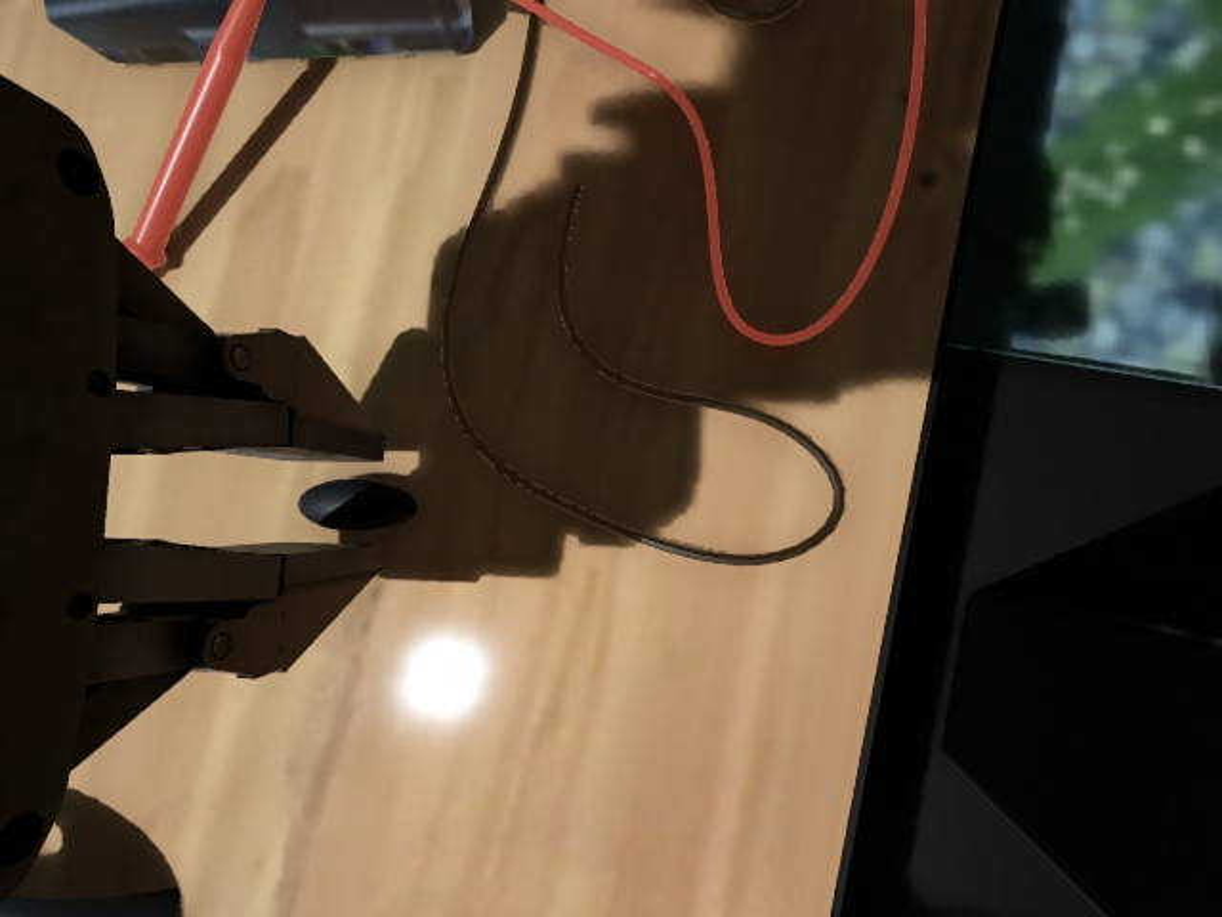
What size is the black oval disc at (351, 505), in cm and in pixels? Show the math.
Real size ~ 3.1 cm
Opposite edges: (297, 505), (418, 505)
Size in pixels = 418 - 297 = 121 px
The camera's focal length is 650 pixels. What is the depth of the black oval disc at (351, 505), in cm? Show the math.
Depth = focal length * real size / size in pixels = 650 * 3.1 / 121 = 16.7 cm
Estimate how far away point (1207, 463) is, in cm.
53.4
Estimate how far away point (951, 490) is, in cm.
56.1
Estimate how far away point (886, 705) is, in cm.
55.3
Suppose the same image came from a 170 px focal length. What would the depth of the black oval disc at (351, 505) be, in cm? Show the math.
Depth = focal length * real size / size in pixels = 170 * 3.1 / 121 = 4.4 cm
